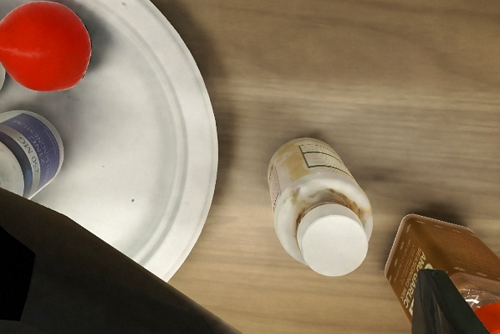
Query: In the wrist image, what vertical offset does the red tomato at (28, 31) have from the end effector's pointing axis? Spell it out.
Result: Sixty-five millimetres up
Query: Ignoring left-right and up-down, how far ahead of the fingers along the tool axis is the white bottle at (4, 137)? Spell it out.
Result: Eighty-eight millimetres
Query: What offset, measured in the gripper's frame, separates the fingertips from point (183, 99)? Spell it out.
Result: Thirty-five millimetres left, twenty-eight millimetres up, one hundred eighteen millimetres forward
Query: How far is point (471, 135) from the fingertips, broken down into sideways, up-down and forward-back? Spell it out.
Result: One hundred twenty-four millimetres right, four millimetres up, one hundred thirty-five millimetres forward
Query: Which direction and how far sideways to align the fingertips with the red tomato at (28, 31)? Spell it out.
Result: One hundred two millimetres left
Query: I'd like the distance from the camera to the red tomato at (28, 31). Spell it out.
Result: Two hundred thirty-two millimetres
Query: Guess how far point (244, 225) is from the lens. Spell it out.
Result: Two hundred ninety-nine millimetres
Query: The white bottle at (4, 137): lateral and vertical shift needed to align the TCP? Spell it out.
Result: One hundred fifteen millimetres left, seventeen millimetres up
